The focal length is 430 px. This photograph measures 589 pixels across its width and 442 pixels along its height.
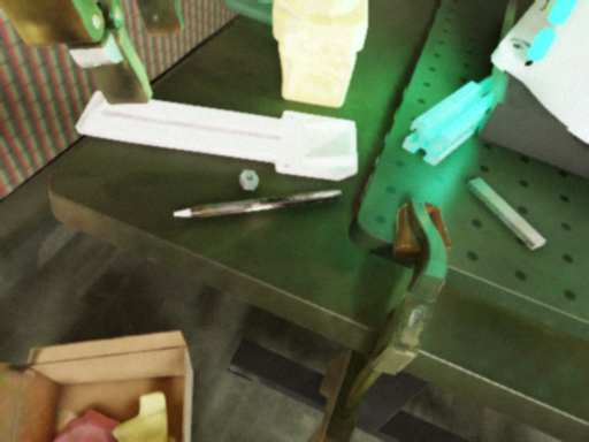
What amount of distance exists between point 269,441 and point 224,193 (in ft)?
2.54

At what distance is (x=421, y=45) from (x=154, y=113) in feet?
0.84

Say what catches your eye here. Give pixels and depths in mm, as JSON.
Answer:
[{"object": "white bracket", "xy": [331, 153], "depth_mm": 276}, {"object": "stylus", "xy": [246, 207], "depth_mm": 235}, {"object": "small rectangular bar", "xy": [497, 208], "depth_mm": 248}]

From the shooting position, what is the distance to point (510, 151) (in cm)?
29.3

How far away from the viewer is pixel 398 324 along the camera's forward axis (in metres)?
0.17

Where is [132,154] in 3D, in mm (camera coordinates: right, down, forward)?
(-95, -39, 255)

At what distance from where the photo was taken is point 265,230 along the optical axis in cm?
23.4

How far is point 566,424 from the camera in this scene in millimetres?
197

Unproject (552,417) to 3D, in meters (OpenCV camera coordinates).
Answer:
(0.118, 0.089, 0.198)

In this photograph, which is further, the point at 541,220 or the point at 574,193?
the point at 574,193

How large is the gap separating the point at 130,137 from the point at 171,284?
0.85 m

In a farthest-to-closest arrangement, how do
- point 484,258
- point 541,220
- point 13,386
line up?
point 13,386
point 541,220
point 484,258

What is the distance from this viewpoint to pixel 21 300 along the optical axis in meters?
0.98

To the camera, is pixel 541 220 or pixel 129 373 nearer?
pixel 541 220

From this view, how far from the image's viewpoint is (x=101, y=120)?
0.864ft

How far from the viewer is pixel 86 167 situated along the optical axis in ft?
0.80

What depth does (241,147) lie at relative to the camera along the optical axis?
266mm

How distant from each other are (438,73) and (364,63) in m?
0.06
